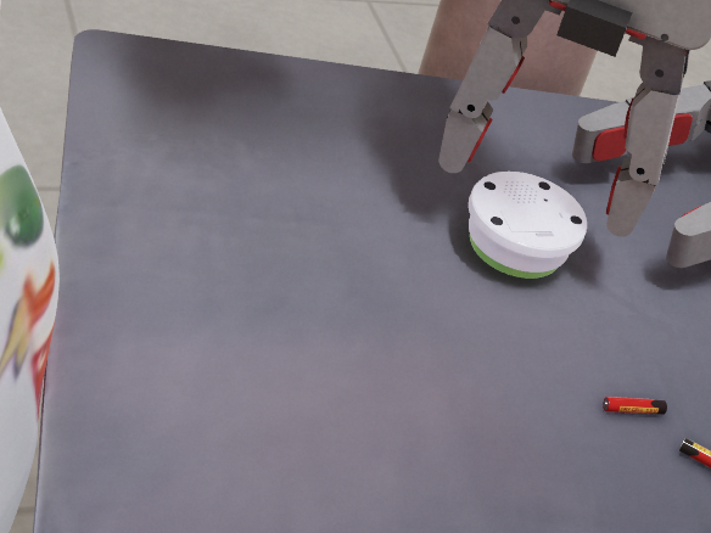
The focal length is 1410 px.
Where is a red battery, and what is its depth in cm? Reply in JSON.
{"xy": [634, 408], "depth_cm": 94.1}
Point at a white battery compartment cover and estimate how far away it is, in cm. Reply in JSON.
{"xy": [547, 218], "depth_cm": 101.8}
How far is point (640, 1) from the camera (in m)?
0.90
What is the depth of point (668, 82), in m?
0.92
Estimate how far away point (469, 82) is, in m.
0.96
